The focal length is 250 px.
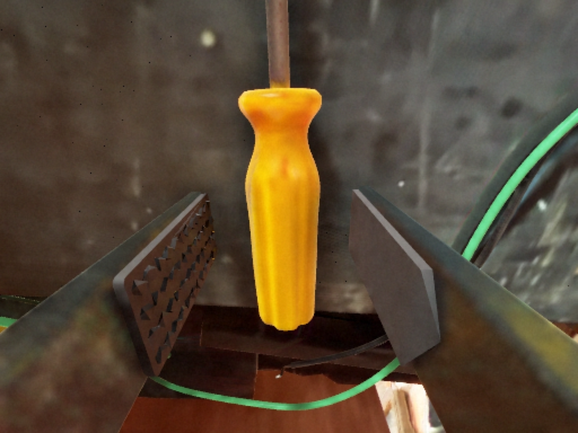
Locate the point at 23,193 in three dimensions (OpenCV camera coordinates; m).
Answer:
(-0.105, -0.009, 0.099)

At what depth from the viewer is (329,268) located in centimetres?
11.2

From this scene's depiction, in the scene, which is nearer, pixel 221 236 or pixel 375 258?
pixel 375 258

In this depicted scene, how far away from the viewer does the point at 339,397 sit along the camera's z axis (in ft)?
0.454

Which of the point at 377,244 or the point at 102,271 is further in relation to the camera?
the point at 377,244

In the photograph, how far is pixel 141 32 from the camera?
79 millimetres

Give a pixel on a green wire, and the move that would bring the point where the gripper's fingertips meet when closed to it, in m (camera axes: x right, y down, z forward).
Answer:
(551, 139), offset (0.091, -0.028, -0.009)

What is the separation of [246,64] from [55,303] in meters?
0.080

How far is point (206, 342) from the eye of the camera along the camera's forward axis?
208 mm

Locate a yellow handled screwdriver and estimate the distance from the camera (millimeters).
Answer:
(273,210), 75 millimeters

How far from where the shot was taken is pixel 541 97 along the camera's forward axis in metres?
0.086

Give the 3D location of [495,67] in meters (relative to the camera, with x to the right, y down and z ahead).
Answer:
(0.068, -0.049, 0.082)

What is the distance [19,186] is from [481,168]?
0.179 m

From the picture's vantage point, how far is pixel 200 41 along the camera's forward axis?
0.080 metres

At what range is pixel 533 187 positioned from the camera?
0.098 metres

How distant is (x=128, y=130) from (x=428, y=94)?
0.106m

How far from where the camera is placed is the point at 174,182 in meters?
0.097

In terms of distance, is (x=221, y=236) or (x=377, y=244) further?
(x=221, y=236)

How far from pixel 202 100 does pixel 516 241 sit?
13.8cm
